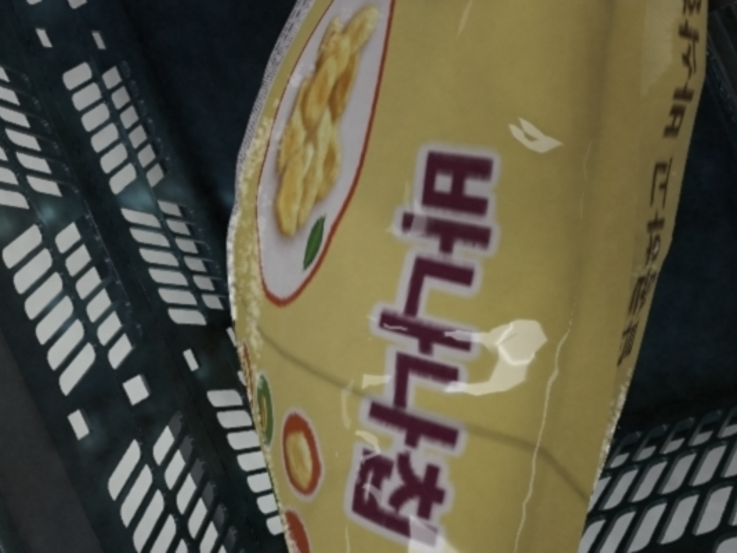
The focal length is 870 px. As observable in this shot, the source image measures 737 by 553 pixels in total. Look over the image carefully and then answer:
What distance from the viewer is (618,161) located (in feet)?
0.342

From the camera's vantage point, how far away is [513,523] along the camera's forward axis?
124 mm

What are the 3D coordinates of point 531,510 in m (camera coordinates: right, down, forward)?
(0.023, 0.033, 0.122)

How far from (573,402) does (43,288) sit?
1.060ft

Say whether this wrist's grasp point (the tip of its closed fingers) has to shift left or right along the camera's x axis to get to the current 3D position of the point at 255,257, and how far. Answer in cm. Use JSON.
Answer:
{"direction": "left", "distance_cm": 2.0}

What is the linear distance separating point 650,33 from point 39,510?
0.588ft

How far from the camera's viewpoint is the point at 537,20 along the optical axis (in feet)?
0.363

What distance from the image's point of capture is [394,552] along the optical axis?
0.135 metres

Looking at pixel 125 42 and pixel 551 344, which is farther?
pixel 125 42

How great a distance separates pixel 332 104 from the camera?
0.488 ft

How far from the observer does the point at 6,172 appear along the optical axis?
38.0cm

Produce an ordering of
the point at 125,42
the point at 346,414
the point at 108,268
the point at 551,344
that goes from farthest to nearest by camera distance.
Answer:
the point at 125,42 → the point at 108,268 → the point at 346,414 → the point at 551,344

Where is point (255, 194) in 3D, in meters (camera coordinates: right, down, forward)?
(-0.023, -0.017, 0.180)

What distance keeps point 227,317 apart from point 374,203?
0.653 feet

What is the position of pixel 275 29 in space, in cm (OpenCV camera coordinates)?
(-3.4, -9.1, 32.0)

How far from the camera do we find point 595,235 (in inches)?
4.34

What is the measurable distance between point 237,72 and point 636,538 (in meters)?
0.229

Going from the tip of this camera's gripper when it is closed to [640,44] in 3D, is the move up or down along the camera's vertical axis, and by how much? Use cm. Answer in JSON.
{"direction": "up", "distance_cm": 4.1}

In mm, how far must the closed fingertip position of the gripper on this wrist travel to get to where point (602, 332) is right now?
33

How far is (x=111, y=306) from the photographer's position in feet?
0.878

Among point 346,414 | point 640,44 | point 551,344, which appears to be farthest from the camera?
point 346,414

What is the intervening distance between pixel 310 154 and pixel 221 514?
16.8 centimetres

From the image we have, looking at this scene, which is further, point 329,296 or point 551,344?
point 329,296

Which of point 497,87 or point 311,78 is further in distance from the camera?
point 311,78

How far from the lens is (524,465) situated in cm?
12.3

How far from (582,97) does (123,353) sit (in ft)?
1.012

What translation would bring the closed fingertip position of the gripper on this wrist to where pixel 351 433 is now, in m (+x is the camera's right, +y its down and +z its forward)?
(0.000, 0.009, 0.034)
